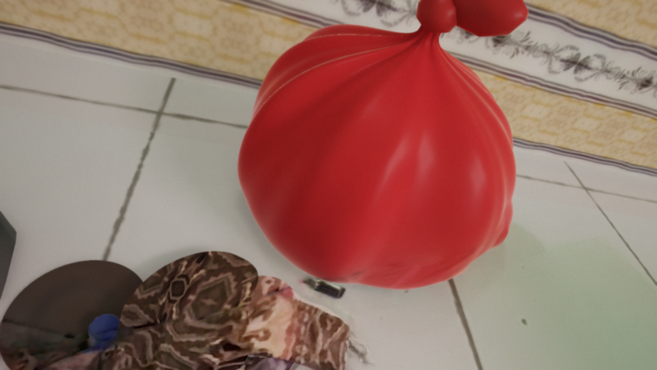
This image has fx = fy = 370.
How far is the small blue cap at (107, 322) away from the red bag at (363, 194)? Use inches. Roughly is fine. Digits only.

7

From the camera, how far is the red bag at (363, 194)? Use inches. Roughly is fine. Digits only.

9

Need the farther of the small black stick at (321, 284) and the small blue cap at (107, 322) from the camera.

small black stick

How far do you reckon the small black stick at (321, 284) is from the surface at (368, 90)? Use inches. Roughly is fine. Digits only.

6

Can you tell me which is farther away, the surface at (269, 226) or the surface at (435, 122)?

surface at (269, 226)

how far away is the surface at (368, 90) from the camera in this shot
Use inches. Roughly is fine. Digits only.

10

How far off is the surface at (341, 196) from the surface at (463, 165)? Use inches. Roughly is fine. Digits only.

3

Let me check the distance from the surface at (383, 102) to the surface at (269, 226). Use inches. Roughly is fine. Digits only.

5

